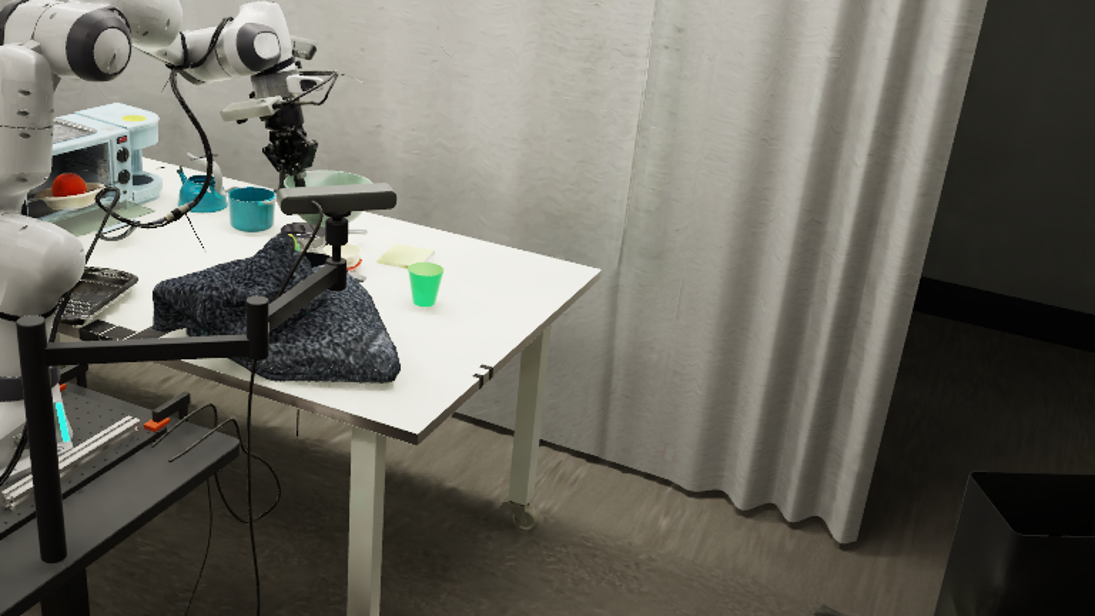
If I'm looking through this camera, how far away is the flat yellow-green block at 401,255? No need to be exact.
9 ft from the camera.

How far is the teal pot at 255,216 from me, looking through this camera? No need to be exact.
The depth is 9 ft.

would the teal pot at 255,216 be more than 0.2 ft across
Yep

